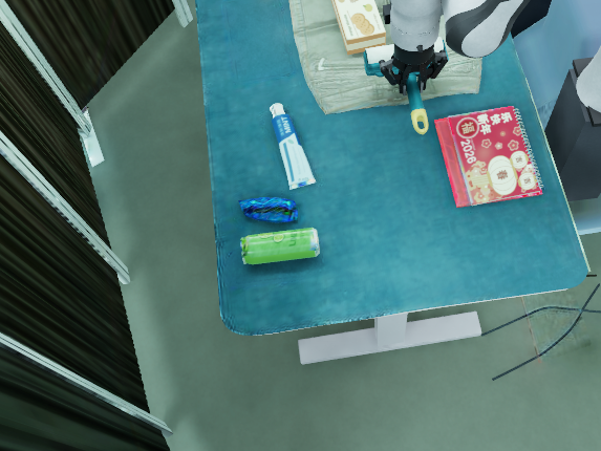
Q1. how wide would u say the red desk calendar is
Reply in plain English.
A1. Around 0.18 m, I'd say.

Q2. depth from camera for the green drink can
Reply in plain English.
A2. That's 1.29 m.

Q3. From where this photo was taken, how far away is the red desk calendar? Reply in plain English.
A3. I'd say 1.41 m.

